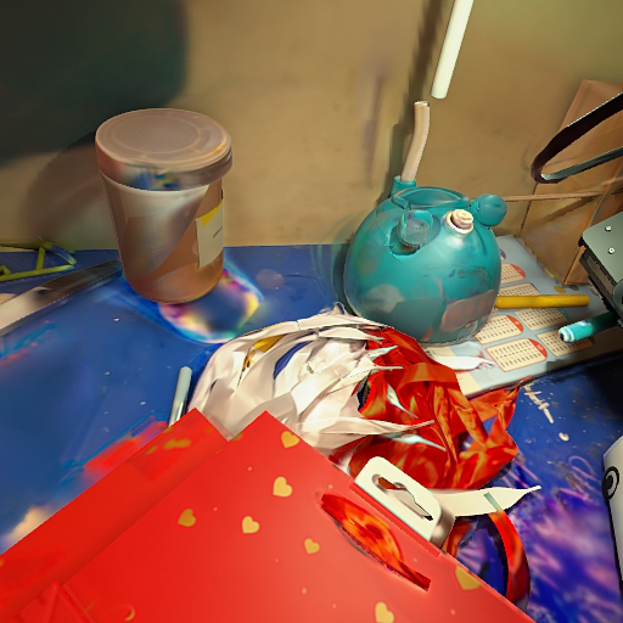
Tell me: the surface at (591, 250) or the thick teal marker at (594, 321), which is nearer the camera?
the surface at (591, 250)
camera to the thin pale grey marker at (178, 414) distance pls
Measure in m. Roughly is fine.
approximately 0.34 m
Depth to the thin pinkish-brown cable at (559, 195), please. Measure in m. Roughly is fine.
approximately 0.43 m
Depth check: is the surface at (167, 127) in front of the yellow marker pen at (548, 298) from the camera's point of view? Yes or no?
yes
